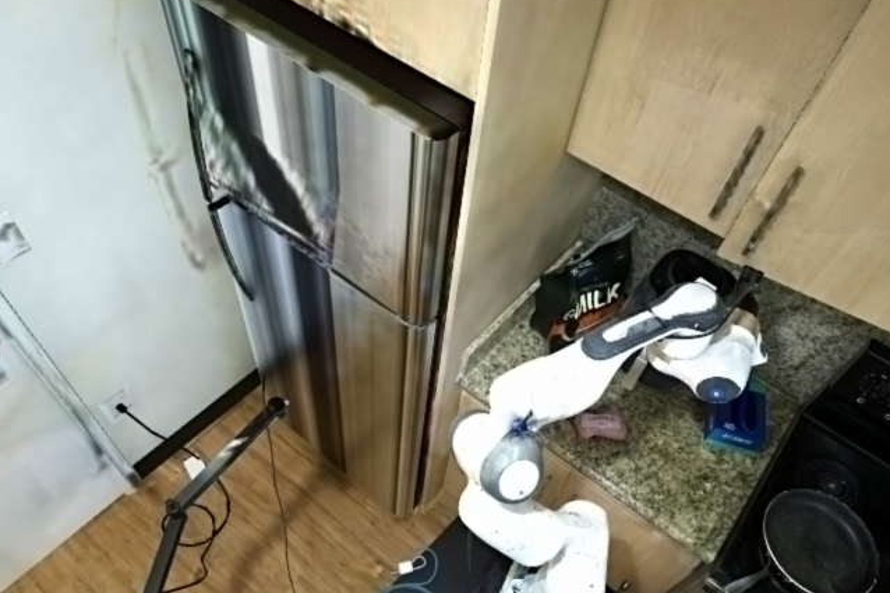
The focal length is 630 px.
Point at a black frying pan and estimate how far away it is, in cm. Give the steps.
Position in the image: (848, 567)
Endpoints: (796, 488), (796, 588)
Apparent size = 588 − 488 = 100 px
True size ≈ 25.1 cm
Distance = focal length × true size / apparent size = 630 × 25.1 / 100 = 158.1 cm
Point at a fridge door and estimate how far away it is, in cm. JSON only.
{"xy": [366, 415], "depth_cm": 196.5}
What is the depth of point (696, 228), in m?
1.70
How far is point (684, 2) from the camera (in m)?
1.10
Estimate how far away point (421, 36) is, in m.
1.03
